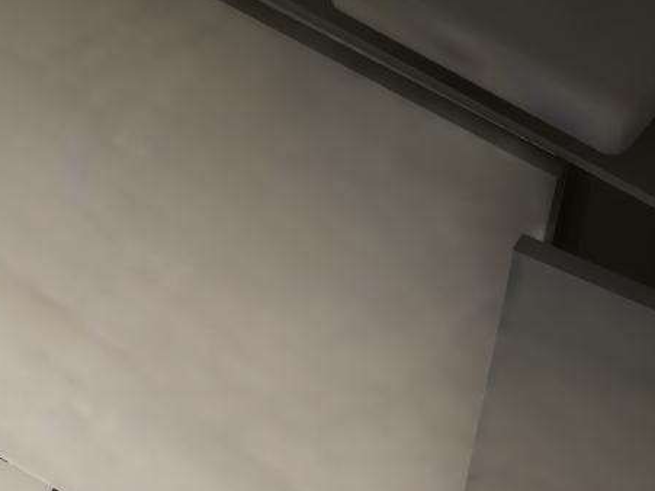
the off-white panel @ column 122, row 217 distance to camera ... 11 ft
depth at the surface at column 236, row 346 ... 11 ft
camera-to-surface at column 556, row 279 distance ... 9 ft
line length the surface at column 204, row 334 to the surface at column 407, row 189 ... 1 ft
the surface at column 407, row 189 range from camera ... 10 ft
